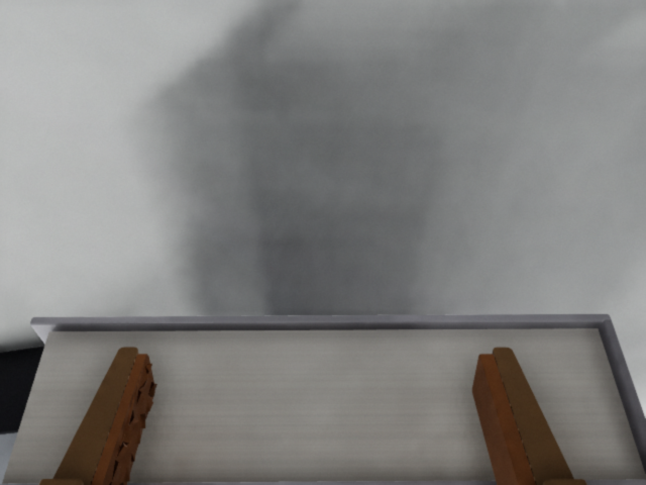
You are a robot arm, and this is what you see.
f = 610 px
[request] I'd like the distance from the camera to the spot at 366,442. [cm] A rough figure will do. Digits only.
[reply] 14
[request] distance from the spot at 478,439 to the spot at 99,259? [cm] A rough figure will do. Digits only.
[reply] 17
[request] What depth would a depth sensor at the camera report for the spot at 99,259? [cm] A rough figure will do. Digits only.
[reply] 24
[request] How distant is the spot at 108,196 from the spot at 366,442? [cm] A rough figure will do. Digits only.
[reply] 13
